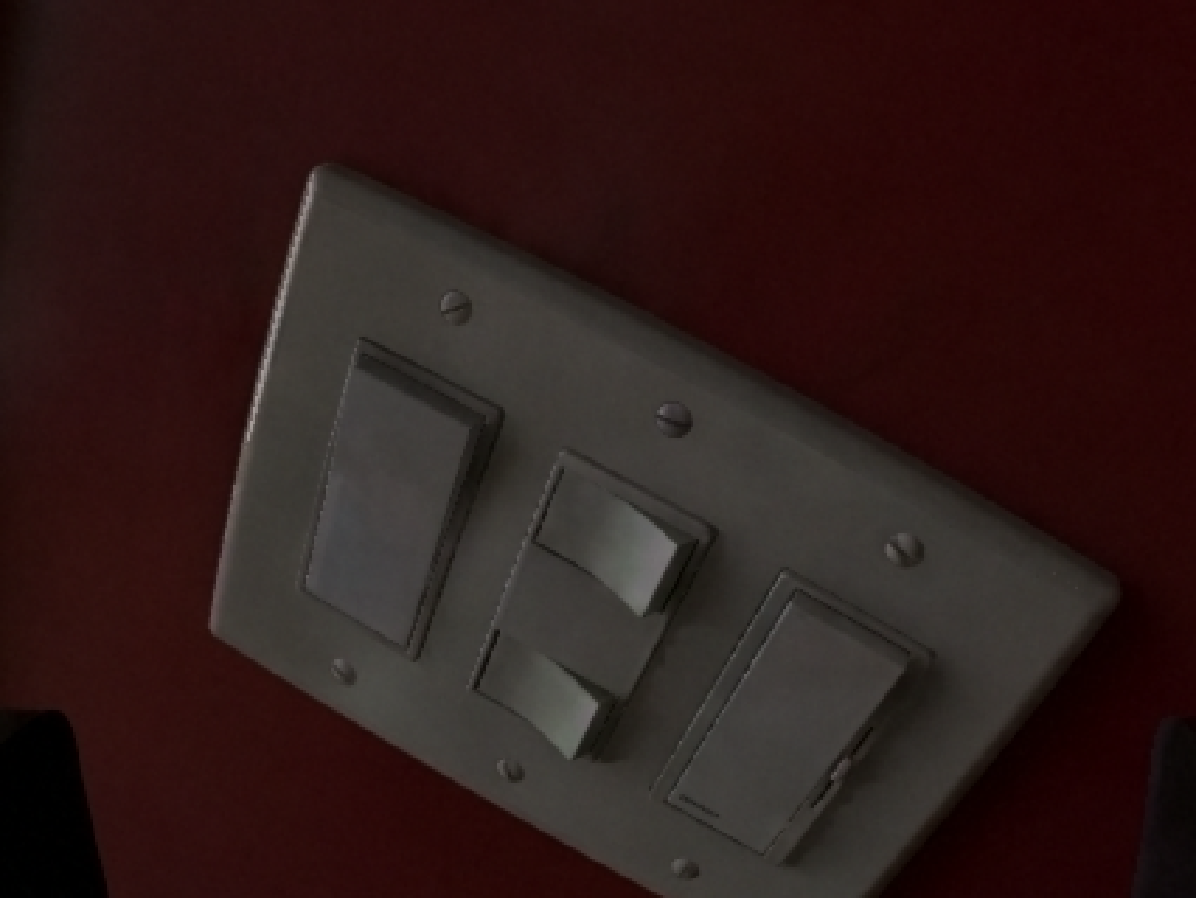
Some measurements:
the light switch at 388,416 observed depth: 8.1 in
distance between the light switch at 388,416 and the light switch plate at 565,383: 1.4 in
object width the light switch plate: 6.6 in
